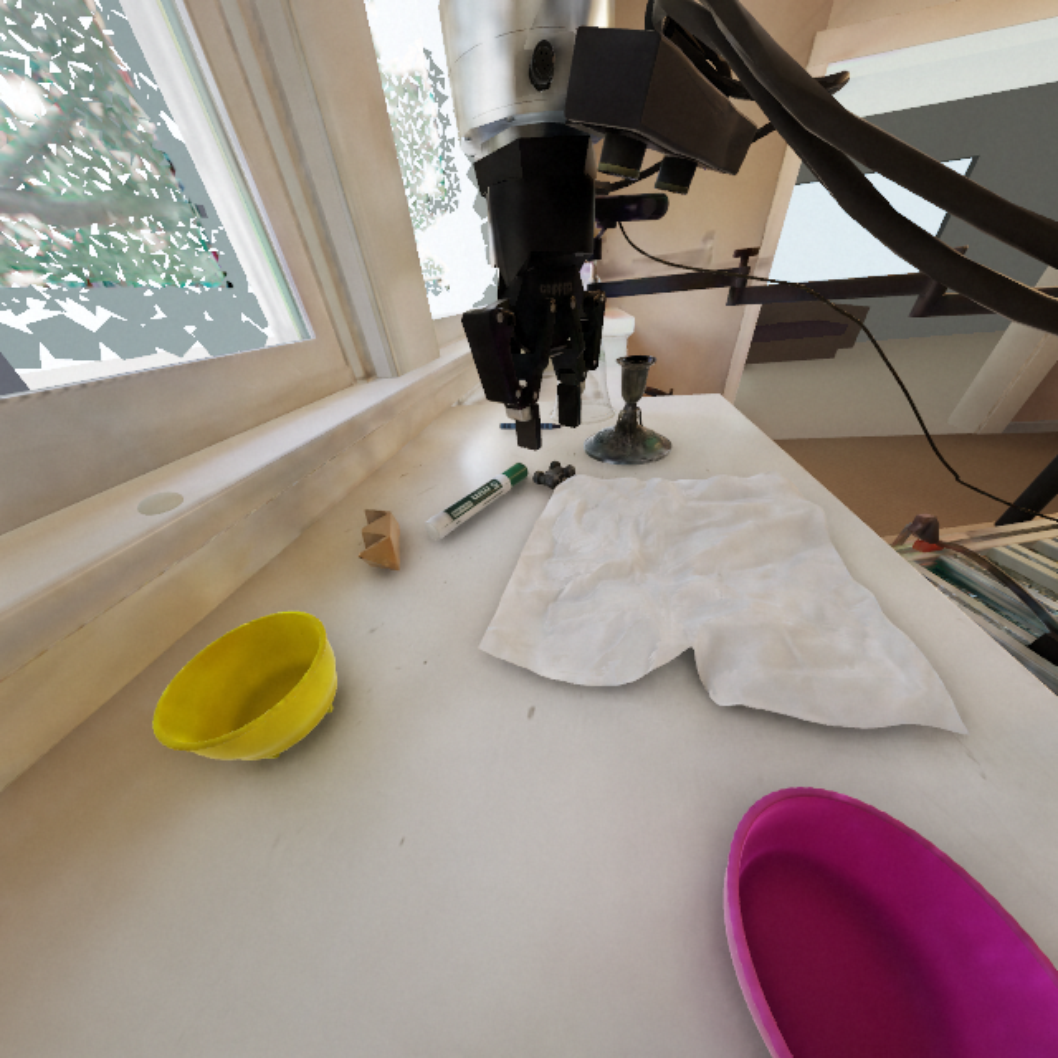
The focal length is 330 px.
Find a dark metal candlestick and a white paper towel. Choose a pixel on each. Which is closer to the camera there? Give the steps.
Dark metal candlestick: pixel (622, 448), depth ~ 34.2 cm
White paper towel: pixel (590, 624), depth ~ 17.4 cm
Compare the depths: 17.4 < 34.2
Closer to the camera: white paper towel
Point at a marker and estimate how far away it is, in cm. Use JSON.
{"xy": [465, 506], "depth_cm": 27.0}
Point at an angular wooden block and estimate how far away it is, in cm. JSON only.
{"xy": [381, 523], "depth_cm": 24.9}
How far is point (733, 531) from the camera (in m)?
0.22
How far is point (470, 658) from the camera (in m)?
0.17
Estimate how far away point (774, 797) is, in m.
0.09
